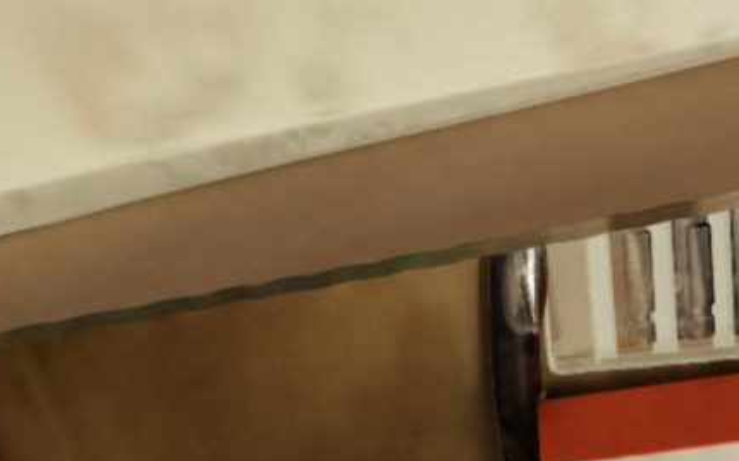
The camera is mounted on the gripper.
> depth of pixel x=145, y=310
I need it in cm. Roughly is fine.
13 centimeters.
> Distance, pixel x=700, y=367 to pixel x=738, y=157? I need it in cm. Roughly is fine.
11 centimeters.
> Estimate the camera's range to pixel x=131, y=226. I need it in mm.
193 millimeters.
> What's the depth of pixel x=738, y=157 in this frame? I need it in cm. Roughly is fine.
13 centimeters.
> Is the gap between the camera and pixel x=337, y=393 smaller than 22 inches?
Yes.
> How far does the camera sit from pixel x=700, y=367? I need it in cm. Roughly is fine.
23 centimeters.
